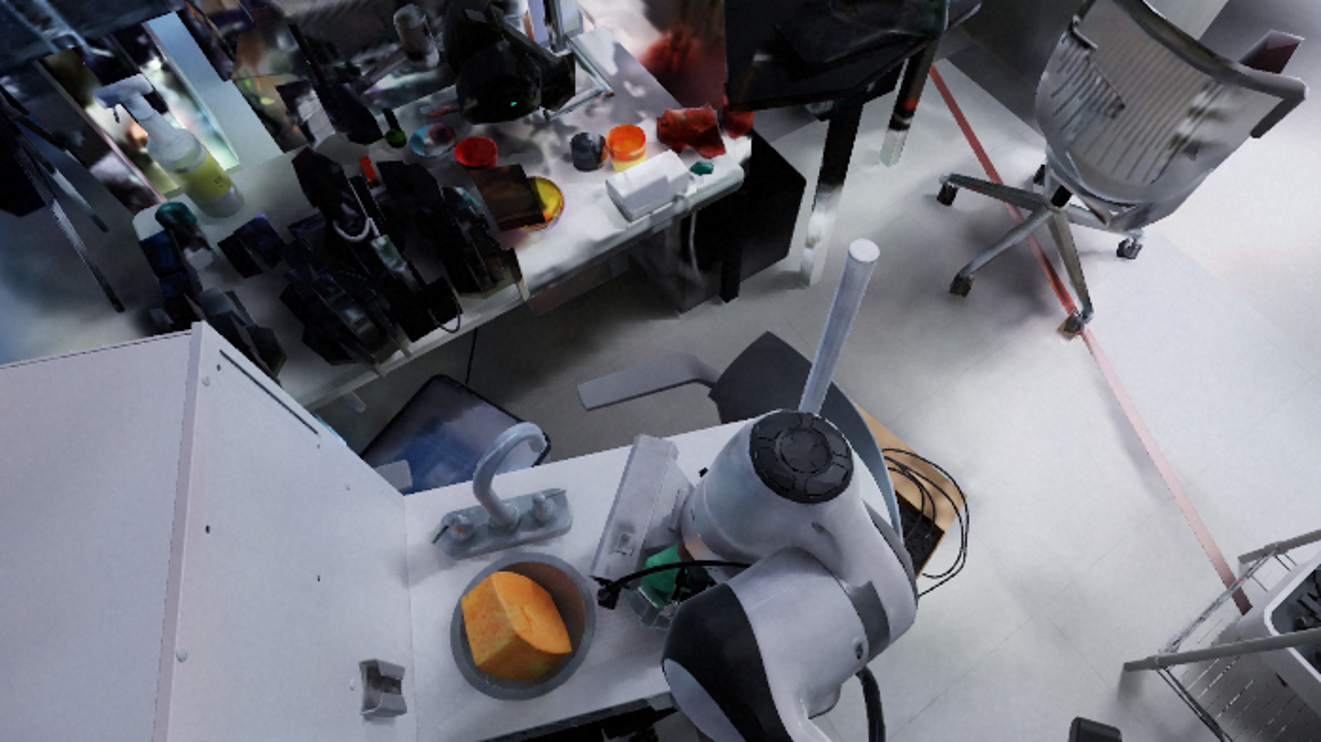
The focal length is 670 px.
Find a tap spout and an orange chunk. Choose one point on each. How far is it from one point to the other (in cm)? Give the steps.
Tap spout: pixel (502, 441), depth ≈ 69.0 cm
Orange chunk: pixel (519, 648), depth ≈ 71.5 cm
Difference in the image plane ≈ 22.2 cm
Depth difference = 71.5 − 69.0 = 2.5 cm
Distance = √(difference in the image plane² + depth difference²) = √(22.2² + 2.5²) = 22.3 cm
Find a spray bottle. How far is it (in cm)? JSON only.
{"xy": [197, 167], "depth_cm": 125.9}
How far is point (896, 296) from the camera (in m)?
2.083
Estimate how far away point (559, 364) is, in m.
1.932
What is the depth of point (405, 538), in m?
0.811
